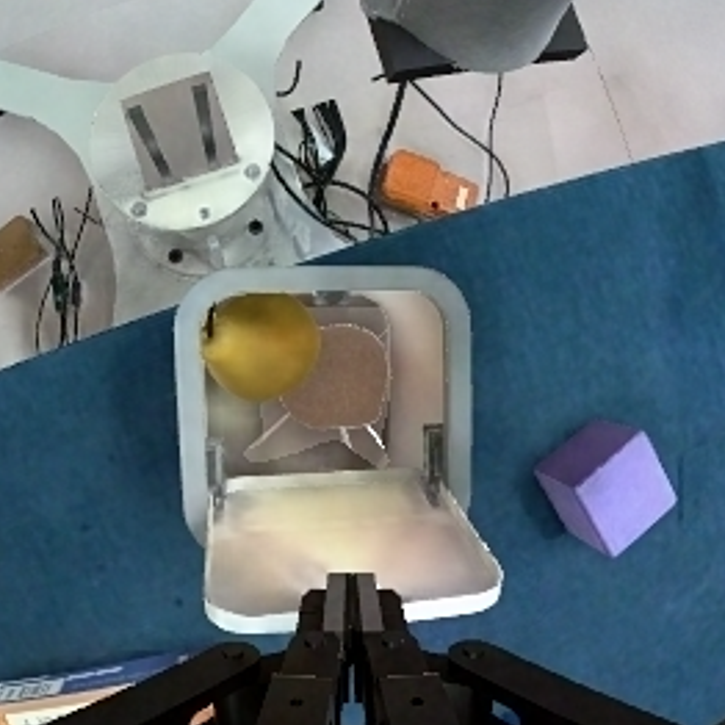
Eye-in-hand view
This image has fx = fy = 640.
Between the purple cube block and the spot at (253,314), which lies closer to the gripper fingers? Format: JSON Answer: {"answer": "spot at (253,314)"}
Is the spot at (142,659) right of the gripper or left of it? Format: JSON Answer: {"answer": "left"}
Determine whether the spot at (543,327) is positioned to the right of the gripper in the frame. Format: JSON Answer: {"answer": true}
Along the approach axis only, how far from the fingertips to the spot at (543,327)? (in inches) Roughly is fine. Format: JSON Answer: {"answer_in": 12}
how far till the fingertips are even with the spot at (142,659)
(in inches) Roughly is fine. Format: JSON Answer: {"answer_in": 10}
